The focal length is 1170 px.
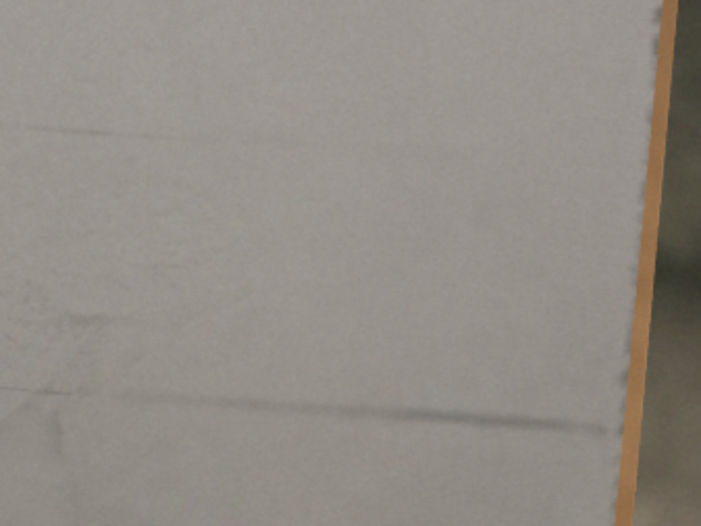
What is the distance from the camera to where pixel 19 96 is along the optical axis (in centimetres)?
40.6

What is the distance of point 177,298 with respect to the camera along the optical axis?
41.0 centimetres

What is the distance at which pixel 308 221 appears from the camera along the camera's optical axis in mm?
406

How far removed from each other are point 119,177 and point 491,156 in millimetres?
129

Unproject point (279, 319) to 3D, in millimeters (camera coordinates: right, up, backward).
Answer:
(-25, -20, -409)

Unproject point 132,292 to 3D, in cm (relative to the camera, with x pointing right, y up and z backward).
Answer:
(-7.6, -1.0, -41.0)

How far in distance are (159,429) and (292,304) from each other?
6.5 cm

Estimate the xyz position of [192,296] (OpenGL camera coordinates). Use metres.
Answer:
(-0.055, -0.012, -0.409)

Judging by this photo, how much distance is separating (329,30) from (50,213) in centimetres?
11.5

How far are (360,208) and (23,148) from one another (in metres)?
0.12

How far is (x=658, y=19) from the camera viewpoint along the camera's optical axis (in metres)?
0.40

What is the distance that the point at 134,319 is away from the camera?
1.347ft

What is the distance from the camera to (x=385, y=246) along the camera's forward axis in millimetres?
406

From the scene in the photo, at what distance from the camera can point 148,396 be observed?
1.353ft

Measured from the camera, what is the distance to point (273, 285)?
40.8 cm

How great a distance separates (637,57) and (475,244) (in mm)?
84

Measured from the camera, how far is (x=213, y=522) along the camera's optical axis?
0.41 metres

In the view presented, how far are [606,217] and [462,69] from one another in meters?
0.07
